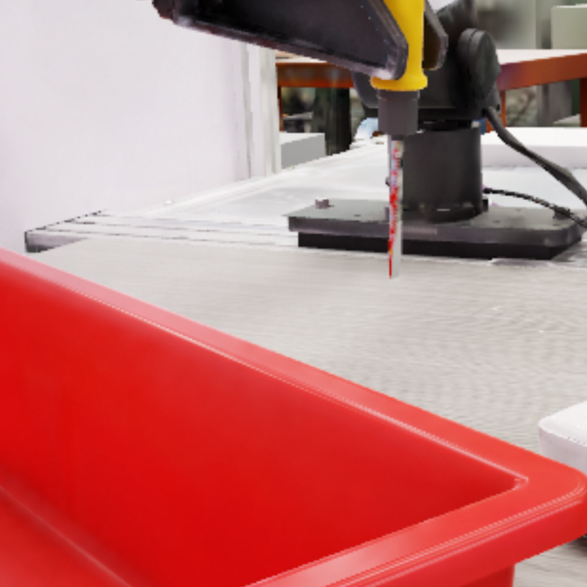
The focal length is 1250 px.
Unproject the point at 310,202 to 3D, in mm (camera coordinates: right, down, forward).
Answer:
(15, -75, 1024)

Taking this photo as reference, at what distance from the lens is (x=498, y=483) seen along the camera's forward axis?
0.229m

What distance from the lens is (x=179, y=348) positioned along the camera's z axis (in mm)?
333

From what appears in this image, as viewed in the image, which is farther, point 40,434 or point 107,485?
point 40,434

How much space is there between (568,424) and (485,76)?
0.382 m

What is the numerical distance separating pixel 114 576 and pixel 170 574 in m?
0.031

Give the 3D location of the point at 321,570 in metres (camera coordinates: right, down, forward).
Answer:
(0.005, 0.043, 0.195)

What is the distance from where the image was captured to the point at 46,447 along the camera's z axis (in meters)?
0.419

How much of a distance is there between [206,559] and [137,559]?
0.042 meters

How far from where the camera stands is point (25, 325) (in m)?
0.426

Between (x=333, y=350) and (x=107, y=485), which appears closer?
(x=107, y=485)

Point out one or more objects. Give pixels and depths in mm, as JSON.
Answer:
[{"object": "yellow screwdriver", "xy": [392, 120], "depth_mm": 422}]

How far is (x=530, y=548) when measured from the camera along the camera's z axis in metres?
0.208

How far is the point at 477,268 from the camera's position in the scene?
755 millimetres

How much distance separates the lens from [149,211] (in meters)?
1.022

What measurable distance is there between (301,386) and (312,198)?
0.762m

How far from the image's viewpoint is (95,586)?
1.213 ft
